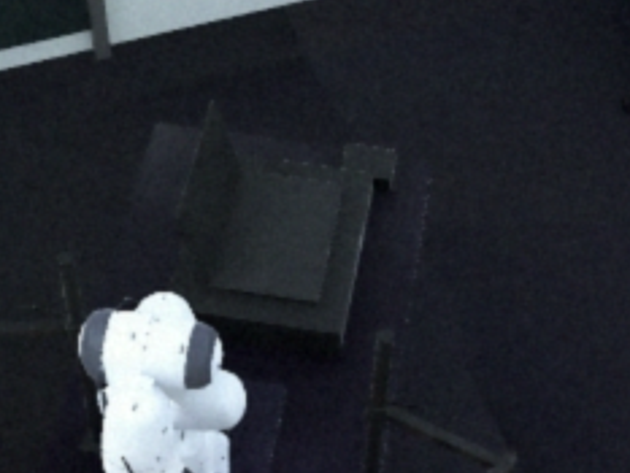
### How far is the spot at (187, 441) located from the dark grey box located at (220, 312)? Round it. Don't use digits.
Forty-nine centimetres

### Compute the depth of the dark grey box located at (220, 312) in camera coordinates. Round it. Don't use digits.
Two hundred ninety-seven centimetres

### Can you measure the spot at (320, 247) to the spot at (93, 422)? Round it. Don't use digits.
Sixty-three centimetres

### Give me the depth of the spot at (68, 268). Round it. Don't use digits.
Two hundred forty-one centimetres

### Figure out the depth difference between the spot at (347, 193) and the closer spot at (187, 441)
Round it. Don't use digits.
Sixty-six centimetres

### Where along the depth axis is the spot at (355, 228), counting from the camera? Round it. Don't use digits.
Three hundred twelve centimetres

